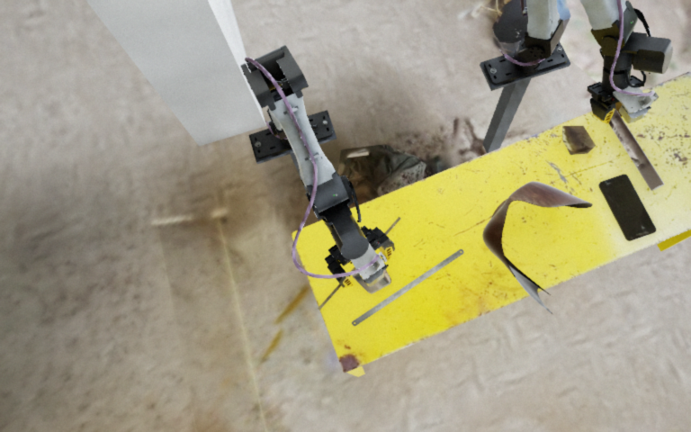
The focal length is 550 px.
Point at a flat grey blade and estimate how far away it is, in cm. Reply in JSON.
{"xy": [372, 310], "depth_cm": 123.8}
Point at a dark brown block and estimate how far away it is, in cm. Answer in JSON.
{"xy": [573, 140], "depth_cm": 129.3}
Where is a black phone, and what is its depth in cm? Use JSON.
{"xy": [620, 201], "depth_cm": 126.3}
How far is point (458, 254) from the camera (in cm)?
126.2
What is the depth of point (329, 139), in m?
1.374
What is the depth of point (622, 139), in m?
1.287
